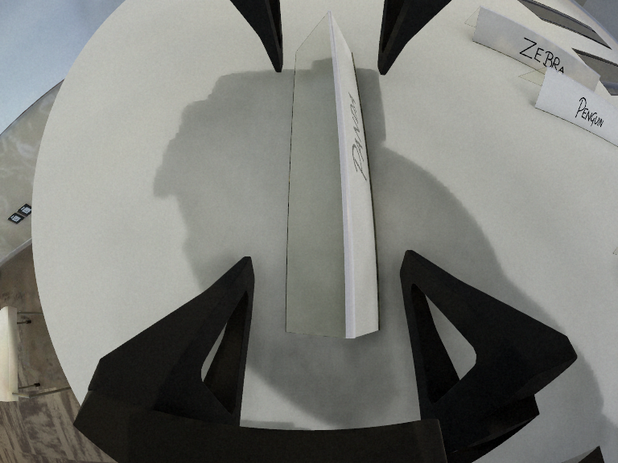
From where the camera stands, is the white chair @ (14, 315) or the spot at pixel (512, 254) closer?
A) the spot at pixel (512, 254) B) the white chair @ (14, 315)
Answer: A
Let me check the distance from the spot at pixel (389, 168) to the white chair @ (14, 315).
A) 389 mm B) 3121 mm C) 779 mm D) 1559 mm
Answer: D
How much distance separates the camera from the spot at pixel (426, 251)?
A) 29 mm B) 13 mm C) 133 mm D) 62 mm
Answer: C
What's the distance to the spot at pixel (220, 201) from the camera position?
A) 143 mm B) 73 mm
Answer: A
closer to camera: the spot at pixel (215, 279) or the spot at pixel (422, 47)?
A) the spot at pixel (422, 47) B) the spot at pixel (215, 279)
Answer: B
